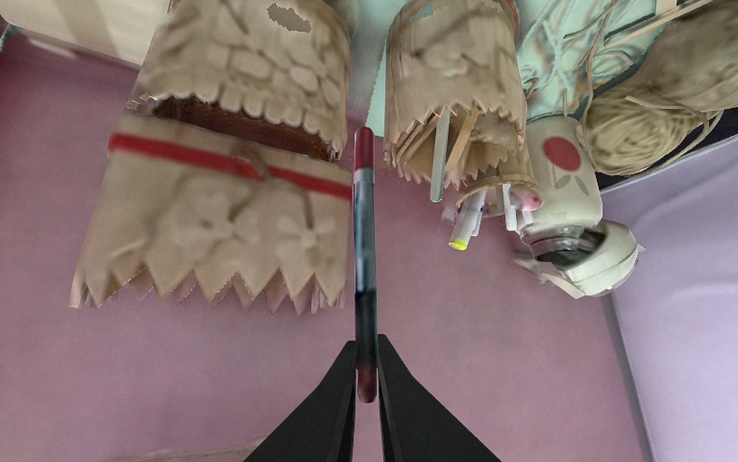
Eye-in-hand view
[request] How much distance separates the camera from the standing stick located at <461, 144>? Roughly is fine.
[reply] 22 cm
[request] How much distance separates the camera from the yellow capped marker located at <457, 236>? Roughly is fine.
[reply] 25 cm
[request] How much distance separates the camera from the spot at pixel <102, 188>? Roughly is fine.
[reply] 12 cm
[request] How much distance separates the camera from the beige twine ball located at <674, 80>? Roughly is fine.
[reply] 19 cm
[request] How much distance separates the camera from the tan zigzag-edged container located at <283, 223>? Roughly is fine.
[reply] 15 cm
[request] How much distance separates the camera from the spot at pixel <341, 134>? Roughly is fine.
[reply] 17 cm
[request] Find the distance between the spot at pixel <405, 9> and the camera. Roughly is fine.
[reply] 19 cm
